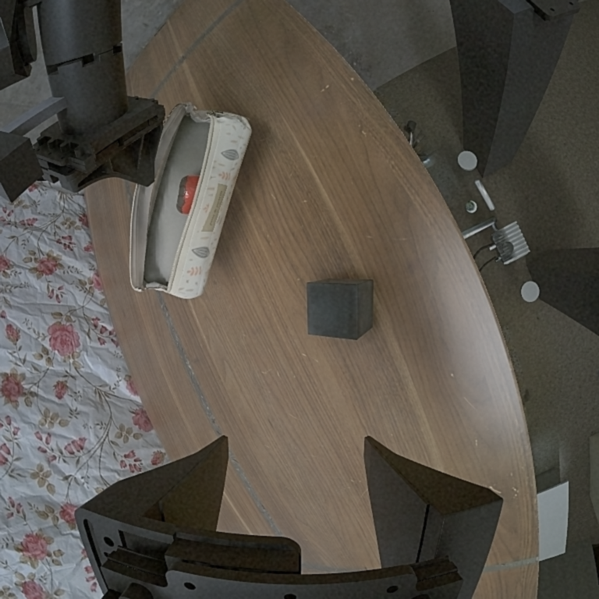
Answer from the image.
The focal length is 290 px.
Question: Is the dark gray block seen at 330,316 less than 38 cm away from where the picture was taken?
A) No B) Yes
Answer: B

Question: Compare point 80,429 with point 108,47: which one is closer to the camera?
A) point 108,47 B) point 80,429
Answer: A

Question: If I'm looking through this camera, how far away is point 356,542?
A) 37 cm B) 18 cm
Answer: A

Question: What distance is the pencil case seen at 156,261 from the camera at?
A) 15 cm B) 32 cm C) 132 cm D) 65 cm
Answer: B

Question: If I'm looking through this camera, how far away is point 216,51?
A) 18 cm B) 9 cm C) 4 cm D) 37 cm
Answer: D

